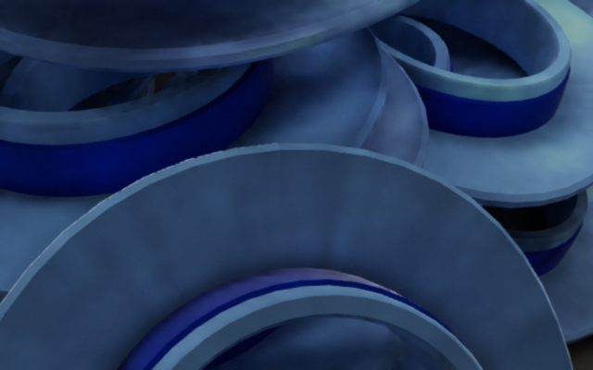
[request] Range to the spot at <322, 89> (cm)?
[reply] 23.3 cm
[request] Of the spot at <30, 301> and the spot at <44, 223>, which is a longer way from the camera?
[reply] The spot at <44, 223>
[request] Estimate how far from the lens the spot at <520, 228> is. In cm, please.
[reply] 36.2 cm
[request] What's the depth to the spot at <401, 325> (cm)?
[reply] 18.3 cm
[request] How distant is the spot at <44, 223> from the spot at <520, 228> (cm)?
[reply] 20.8 cm
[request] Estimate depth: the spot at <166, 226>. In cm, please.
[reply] 18.4 cm
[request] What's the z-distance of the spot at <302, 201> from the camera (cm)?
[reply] 19.2 cm
